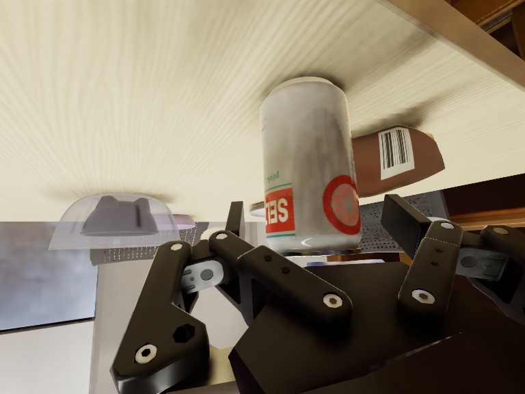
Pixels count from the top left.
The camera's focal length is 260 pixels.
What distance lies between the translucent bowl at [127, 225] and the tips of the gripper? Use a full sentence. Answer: Measured from the fingertips, the translucent bowl is 32.0 cm away.
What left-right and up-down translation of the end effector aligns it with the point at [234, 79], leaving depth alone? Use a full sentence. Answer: The planar move that aligns the end effector with the point at [234, 79] is 4.7 cm left and 7.5 cm up.
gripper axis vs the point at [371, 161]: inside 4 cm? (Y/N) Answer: N
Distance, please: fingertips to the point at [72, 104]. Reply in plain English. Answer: Straight-line range from the fingertips to the point at [72, 104]: 17.0 cm.
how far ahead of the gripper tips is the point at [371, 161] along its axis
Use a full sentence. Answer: In the pointing direction, the distance still to close between the jaws and the point at [371, 161] is 6.8 cm.
